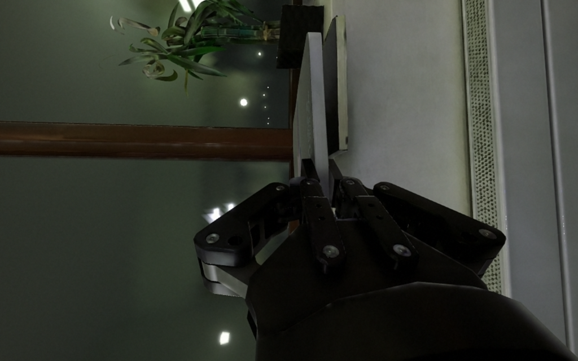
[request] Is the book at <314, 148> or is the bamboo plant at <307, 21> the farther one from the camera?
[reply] The bamboo plant sits farther back.
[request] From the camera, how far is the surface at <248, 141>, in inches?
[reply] Around 14.8 inches.
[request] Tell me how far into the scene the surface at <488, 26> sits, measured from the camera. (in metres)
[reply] The surface at <488, 26> sits about 0.263 metres away.
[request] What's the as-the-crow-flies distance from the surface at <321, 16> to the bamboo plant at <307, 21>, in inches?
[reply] Looks like 0.9 inches.
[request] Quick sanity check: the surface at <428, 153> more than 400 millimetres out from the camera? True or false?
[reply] False.
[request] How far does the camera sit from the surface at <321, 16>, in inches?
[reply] Roughly 13.0 inches from the viewpoint.
